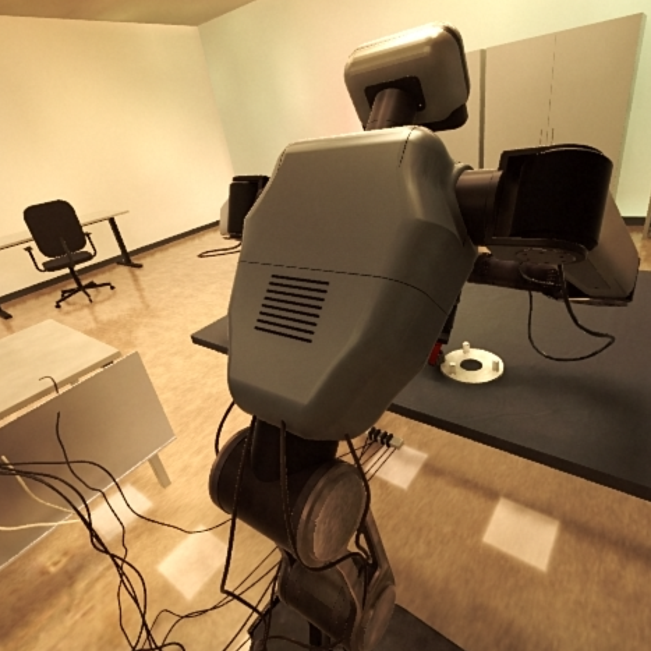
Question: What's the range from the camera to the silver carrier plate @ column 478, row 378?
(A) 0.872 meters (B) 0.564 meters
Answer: A

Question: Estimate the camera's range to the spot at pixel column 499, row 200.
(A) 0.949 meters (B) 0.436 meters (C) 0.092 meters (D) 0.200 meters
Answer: B

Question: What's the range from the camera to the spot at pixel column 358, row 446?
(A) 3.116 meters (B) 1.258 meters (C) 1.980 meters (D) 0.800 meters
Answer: C

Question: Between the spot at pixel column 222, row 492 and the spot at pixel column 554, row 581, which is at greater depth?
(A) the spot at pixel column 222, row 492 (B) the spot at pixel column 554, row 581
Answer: B

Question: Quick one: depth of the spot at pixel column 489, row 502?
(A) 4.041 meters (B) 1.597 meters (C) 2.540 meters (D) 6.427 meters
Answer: B

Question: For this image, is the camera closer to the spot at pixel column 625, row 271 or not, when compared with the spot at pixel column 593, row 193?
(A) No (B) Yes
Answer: A

